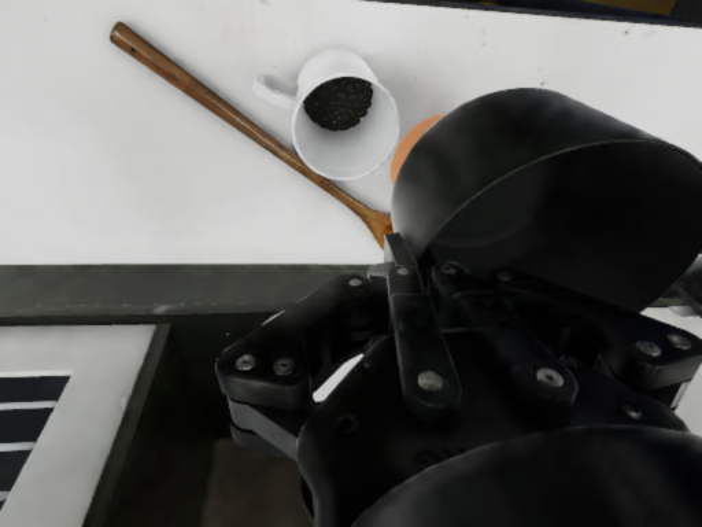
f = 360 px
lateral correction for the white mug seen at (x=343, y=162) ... left
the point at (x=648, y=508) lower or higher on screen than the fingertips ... lower
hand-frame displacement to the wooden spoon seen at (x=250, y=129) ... 3.9in left, 1.5in up, 6.4in forward
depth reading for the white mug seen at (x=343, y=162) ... 10.7in
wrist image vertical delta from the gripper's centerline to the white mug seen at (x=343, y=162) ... 0.7in up
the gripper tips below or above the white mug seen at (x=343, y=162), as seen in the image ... below
